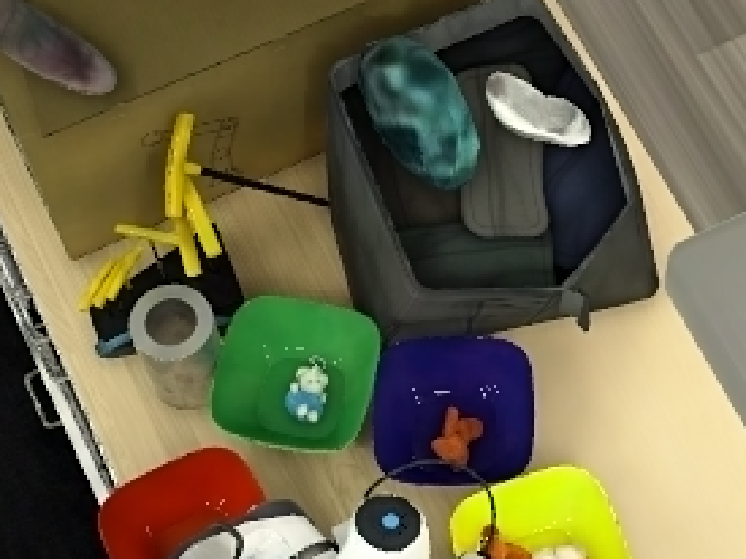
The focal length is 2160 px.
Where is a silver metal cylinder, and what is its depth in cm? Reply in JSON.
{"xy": [191, 326], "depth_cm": 270.3}
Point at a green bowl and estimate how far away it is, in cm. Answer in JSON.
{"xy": [250, 373], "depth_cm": 273.7}
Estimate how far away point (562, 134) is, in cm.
256.8
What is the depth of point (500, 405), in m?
2.726
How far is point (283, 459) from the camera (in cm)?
271.3
